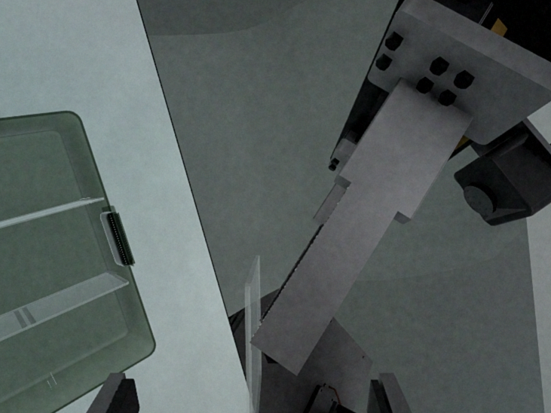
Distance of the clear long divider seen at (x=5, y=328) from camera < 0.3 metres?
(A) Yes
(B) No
A
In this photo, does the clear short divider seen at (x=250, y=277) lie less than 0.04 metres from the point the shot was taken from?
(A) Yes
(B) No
B
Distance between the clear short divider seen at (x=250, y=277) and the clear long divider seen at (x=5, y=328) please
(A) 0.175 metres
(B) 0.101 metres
A
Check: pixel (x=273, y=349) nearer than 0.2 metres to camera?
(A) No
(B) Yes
B
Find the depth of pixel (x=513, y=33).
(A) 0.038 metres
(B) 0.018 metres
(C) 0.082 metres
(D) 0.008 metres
C
